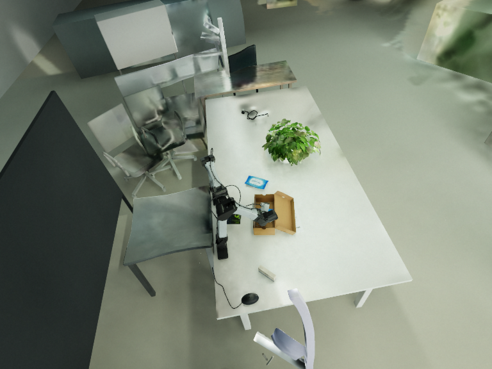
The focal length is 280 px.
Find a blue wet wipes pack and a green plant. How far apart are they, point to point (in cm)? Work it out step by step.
Blue wet wipes pack: pixel (258, 183), depth ≈ 224.5 cm
Green plant: pixel (281, 143), depth ≈ 216.6 cm
Difference in the image plane ≈ 35.3 cm
Depth difference = 224.5 - 216.6 = 7.9 cm
Total distance = √(difference in the image plane² + depth difference²) = √(35.3² + 7.9²) = 36.2 cm
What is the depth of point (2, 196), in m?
1.154
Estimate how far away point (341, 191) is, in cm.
214.1
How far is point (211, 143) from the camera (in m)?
2.679
